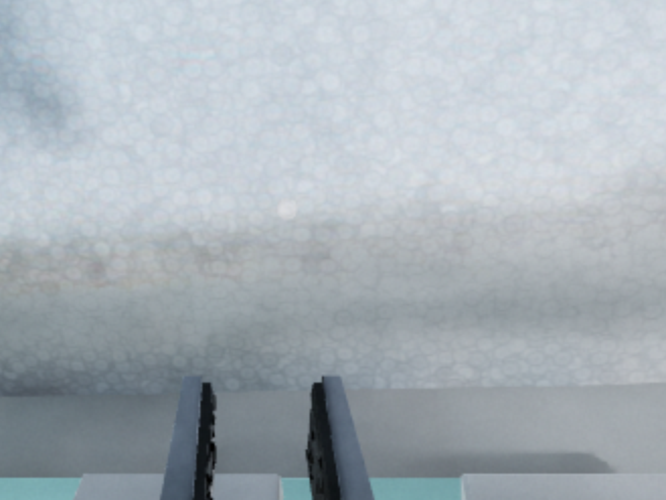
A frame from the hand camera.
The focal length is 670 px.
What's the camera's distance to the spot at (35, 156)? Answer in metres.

Maybe 0.235 metres.

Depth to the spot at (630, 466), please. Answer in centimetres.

25.1 centimetres, roughly.

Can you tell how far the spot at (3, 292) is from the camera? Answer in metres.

Looks like 0.263 metres.

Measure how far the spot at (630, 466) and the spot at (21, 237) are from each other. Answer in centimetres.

Around 23.0 centimetres, point to point.

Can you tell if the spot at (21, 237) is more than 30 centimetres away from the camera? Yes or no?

no

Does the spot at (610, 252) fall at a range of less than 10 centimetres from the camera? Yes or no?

no

